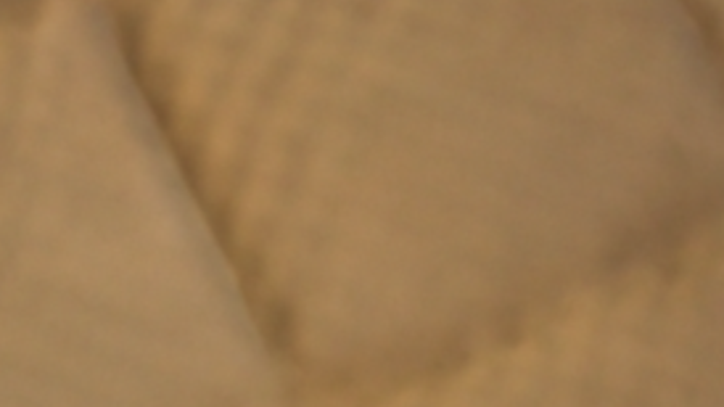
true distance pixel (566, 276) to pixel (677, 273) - 1.0 cm.
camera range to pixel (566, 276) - 46.8 cm.
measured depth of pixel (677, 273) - 46.8 cm.
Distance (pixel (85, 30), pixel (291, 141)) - 2.3 cm.
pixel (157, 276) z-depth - 46.5 cm.
